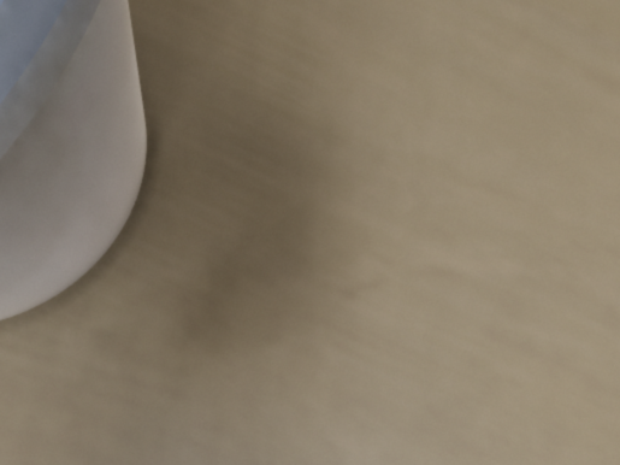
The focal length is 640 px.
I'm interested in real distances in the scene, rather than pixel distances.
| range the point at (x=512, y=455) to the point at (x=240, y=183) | 203 millimeters |
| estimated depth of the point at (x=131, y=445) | 314 millimeters |
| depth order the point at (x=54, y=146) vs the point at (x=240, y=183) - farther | The point at (x=240, y=183) |
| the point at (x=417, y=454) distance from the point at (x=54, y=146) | 253 millimeters |
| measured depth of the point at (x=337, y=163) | 352 millimeters |
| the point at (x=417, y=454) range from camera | 333 millimeters |
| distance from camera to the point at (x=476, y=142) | 365 millimeters |
